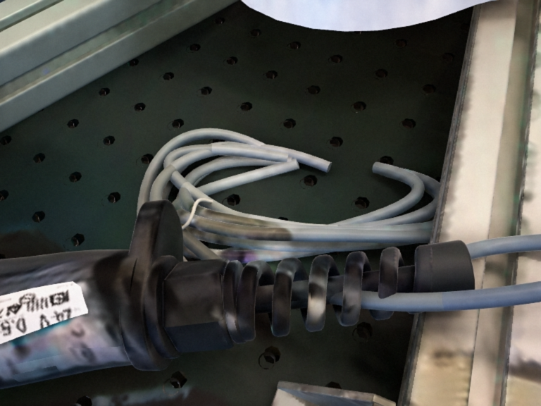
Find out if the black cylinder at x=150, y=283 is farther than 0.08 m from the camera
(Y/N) Y
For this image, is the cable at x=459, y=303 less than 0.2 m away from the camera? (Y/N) Y
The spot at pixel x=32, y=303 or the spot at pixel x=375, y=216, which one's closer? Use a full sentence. Out of the spot at pixel x=375, y=216 and the spot at pixel x=32, y=303, closest to the camera is the spot at pixel x=32, y=303.
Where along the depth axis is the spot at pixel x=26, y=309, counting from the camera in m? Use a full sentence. Looking through the camera, the spot at pixel x=26, y=309 is about 0.147 m away.
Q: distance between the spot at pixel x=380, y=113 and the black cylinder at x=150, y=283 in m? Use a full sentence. The direct distance between the spot at pixel x=380, y=113 and the black cylinder at x=150, y=283 works out to 0.147 m.
